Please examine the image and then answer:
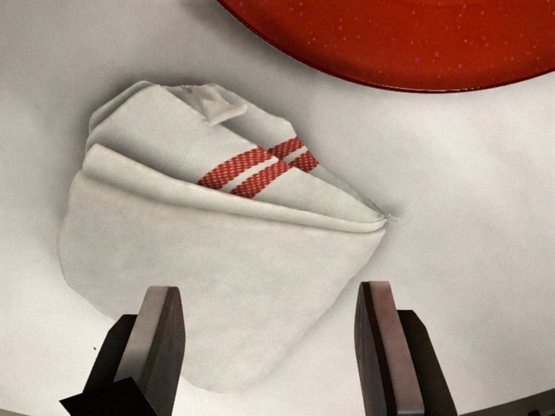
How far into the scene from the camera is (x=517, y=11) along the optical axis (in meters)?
0.199

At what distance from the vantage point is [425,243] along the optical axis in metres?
0.290

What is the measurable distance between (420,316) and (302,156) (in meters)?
0.142

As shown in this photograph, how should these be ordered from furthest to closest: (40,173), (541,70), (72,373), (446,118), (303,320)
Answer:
(72,373) → (303,320) → (40,173) → (446,118) → (541,70)

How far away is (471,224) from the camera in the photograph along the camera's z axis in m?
0.282

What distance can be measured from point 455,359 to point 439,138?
6.68 inches

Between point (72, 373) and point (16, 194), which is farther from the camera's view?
point (72, 373)

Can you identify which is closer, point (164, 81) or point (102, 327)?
point (164, 81)

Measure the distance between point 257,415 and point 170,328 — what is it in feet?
0.986

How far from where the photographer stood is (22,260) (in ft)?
0.987

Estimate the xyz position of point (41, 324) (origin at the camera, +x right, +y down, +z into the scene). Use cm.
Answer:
(-15.9, 7.9, 32.9)

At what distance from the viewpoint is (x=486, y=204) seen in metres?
0.275

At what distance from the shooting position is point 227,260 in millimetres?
252

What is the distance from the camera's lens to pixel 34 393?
0.365 metres

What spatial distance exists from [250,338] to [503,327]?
169 mm

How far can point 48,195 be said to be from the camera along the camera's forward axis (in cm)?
27.7

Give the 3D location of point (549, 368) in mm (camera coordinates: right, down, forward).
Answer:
(191, 113, 343)

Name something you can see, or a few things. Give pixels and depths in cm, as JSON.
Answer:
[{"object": "white cloth", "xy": [178, 193], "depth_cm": 22.9}]
